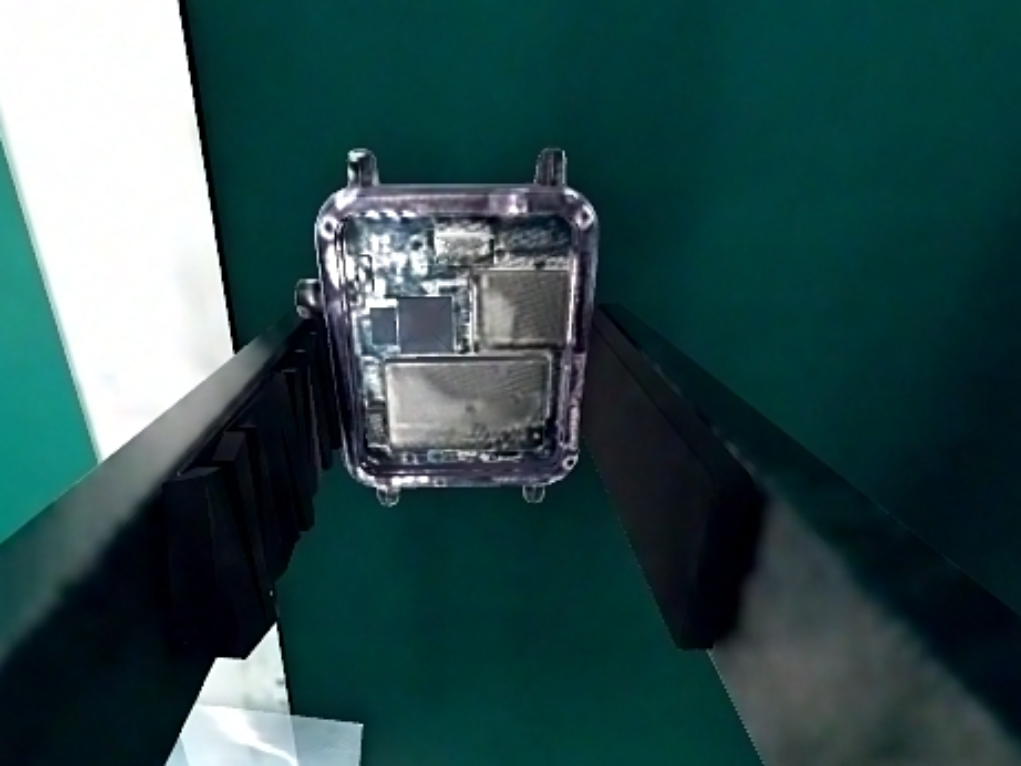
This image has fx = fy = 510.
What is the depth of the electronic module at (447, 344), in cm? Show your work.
Actual span ≈ 4.7 cm
Opposite edges: (447, 184), (447, 486)
Apparent span = 486 - 184 = 302 px
Depth = focal length * actual span / apparent span = 510 * 4.7 / 302 = 7.9 cm
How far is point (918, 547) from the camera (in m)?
0.032
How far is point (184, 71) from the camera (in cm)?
9.2
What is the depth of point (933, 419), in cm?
12.9
